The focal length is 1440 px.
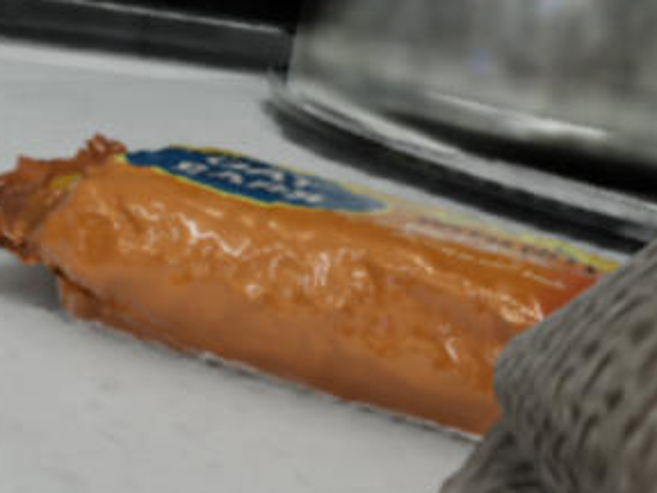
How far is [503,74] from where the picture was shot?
39.1 cm

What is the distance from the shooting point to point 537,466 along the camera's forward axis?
0.441 ft

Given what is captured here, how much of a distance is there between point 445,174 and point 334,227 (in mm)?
196

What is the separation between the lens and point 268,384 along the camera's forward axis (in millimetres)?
215

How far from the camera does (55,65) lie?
1.692 ft

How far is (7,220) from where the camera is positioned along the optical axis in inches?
9.19

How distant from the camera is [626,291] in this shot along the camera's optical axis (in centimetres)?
12.6

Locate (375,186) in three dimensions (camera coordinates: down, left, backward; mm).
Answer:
(-17, -13, -404)

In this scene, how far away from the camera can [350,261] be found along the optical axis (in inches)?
8.21

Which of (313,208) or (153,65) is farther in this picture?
(153,65)

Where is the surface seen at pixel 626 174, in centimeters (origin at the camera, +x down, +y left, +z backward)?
(-2.0, -8.1, -39.7)

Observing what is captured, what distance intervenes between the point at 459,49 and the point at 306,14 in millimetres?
67

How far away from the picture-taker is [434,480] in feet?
0.63

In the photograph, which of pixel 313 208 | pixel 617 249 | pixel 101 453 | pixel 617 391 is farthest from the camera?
pixel 617 249

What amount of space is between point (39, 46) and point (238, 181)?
355mm

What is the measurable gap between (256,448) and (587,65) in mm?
227

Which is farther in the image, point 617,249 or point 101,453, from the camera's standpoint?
point 617,249
